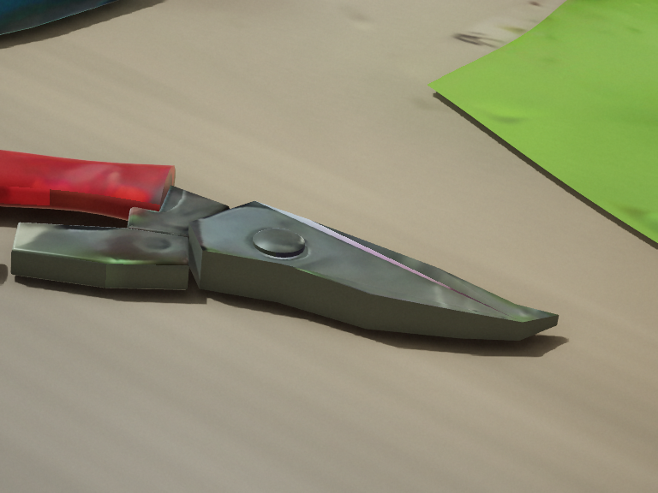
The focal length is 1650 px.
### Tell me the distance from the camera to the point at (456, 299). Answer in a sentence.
The estimated depth of the point at (456, 299) from the camera is 14.3 inches.

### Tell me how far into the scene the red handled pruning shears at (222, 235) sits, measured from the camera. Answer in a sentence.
The red handled pruning shears at (222, 235) is at a depth of 14.6 inches.

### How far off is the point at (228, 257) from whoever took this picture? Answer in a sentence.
Seen from the camera, the point at (228, 257) lies at a depth of 14.3 inches.

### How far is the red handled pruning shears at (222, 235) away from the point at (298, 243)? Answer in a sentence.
The estimated distance from the point at (298, 243) to the red handled pruning shears at (222, 235) is 0.7 inches.

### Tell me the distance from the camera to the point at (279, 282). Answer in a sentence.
In camera coordinates, the point at (279, 282) has a depth of 14.3 inches.

